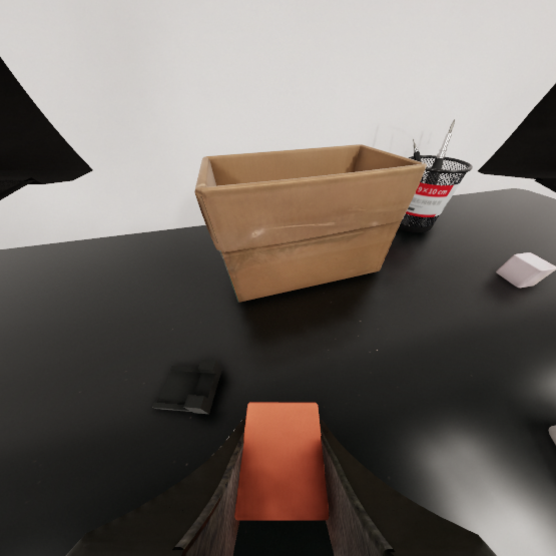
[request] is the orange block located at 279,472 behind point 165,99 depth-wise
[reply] no
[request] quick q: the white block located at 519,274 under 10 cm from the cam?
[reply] no
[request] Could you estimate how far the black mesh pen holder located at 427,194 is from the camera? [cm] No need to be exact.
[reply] The black mesh pen holder located at 427,194 sits 28 cm from the camera.
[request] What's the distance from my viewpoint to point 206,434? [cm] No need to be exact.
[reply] The distance between the lens and point 206,434 is 14 cm.
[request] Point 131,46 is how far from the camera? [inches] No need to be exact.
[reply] The estimated depth of point 131,46 from the camera is 9 in.
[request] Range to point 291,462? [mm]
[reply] The depth of point 291,462 is 72 mm.
